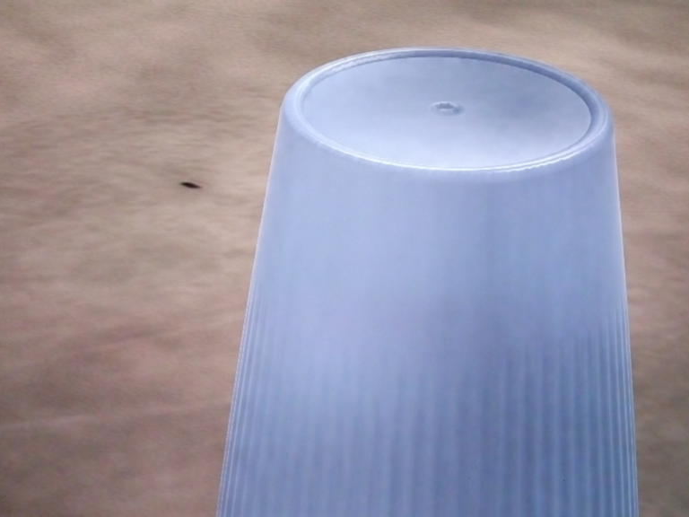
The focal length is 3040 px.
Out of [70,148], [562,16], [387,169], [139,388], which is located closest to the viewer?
[387,169]

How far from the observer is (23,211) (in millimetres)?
720

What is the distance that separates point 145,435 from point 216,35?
0.737ft

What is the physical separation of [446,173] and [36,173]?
0.271 metres

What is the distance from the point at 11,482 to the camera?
0.605 meters

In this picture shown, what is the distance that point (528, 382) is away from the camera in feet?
1.636

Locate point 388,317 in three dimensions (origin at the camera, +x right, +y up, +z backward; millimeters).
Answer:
(7, -10, -493)

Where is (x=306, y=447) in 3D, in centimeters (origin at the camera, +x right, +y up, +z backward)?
(-0.6, -3.1, -50.7)

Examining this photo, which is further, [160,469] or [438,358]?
[160,469]

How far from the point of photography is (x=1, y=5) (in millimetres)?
841

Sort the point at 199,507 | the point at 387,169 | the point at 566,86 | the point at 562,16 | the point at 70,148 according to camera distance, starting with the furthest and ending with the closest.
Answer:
the point at 562,16 > the point at 70,148 > the point at 199,507 > the point at 566,86 > the point at 387,169

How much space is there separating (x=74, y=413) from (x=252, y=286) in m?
0.121

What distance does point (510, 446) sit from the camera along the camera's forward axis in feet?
1.644

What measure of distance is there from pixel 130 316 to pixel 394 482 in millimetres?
181

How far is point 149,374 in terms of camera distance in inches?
25.49

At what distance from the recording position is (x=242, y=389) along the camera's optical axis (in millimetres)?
523

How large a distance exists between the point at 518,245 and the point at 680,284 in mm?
210

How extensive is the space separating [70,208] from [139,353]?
0.250ft

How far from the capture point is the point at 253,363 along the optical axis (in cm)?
51.7

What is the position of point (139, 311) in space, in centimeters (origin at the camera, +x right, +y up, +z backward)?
(-4.5, -1.2, -67.5)

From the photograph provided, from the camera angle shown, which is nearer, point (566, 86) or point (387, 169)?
point (387, 169)

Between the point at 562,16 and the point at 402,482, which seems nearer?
the point at 402,482

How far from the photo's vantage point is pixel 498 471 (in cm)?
50.2
